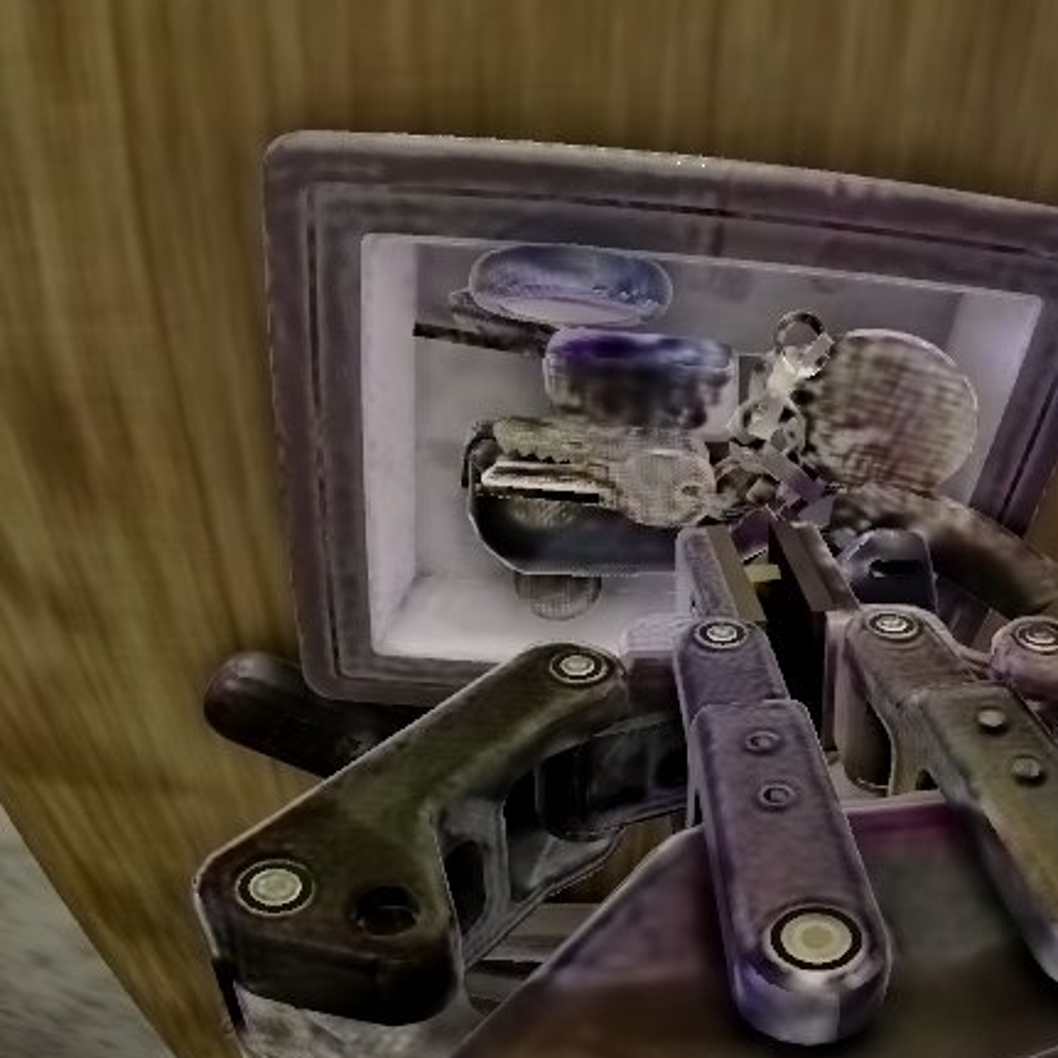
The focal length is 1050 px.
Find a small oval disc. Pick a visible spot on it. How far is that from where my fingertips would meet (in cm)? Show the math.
Where the fingertips would meet: at (744, 582), depth: about 17.2 cm
Small oval disc: at (634, 293), depth: about 17.8 cm
Ahead = object depth - fingertip depth = 17.8 - 17.2 = 0.6 cm
Right of the fingertips: about -1.8 cm
Down from the fingertips: about -4.9 cm
Distance = sqrt(ahead^2 + right^2 + down^2) = sqrt(0.6^2 + (-1.8)^2 + (-4.9)^2) = 5.3 cm
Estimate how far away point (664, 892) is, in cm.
8.6
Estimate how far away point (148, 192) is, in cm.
19.9
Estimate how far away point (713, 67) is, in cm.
18.7
